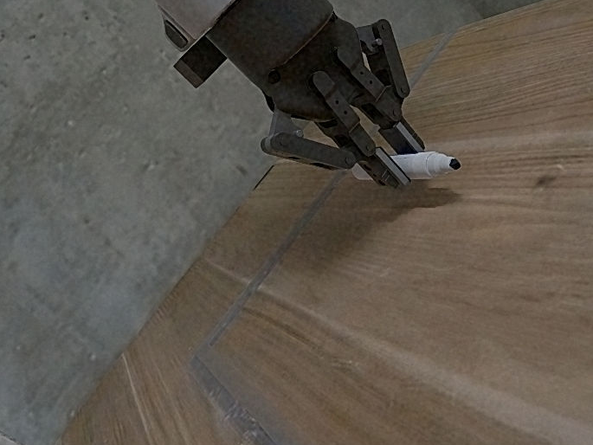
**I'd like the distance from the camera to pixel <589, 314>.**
8.0 inches

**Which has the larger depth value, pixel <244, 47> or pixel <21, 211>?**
pixel <21, 211>

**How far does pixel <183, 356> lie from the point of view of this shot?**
19.8 inches

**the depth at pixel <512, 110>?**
14.5 inches

